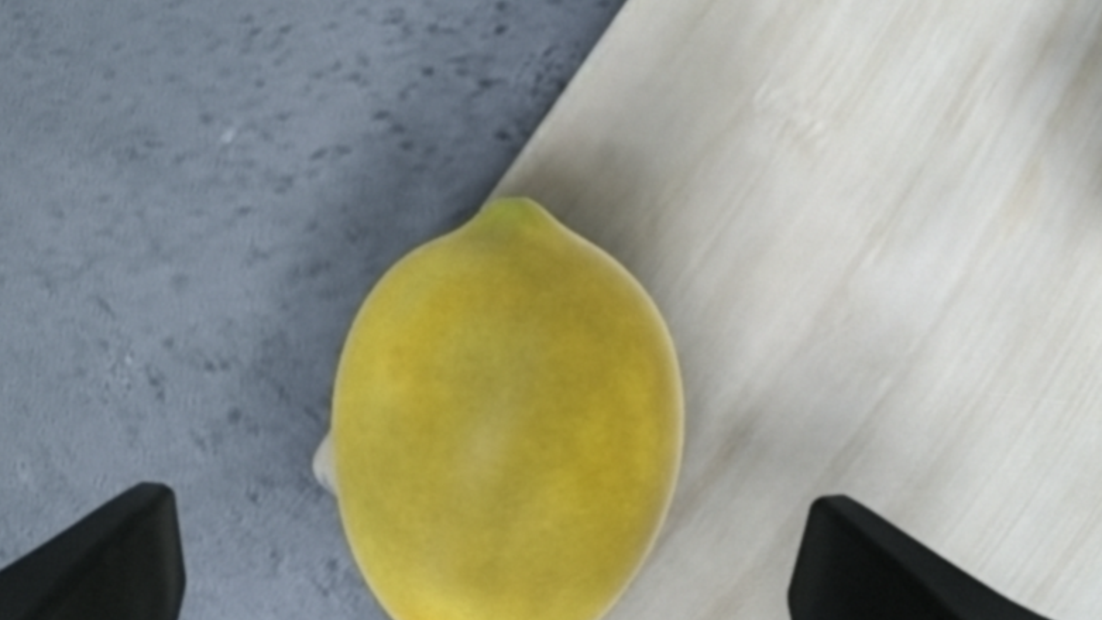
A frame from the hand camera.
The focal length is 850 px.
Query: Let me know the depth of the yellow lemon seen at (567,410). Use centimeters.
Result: The depth is 12.5 centimeters.
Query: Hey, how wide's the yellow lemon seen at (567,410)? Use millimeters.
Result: Probably around 63 millimeters.
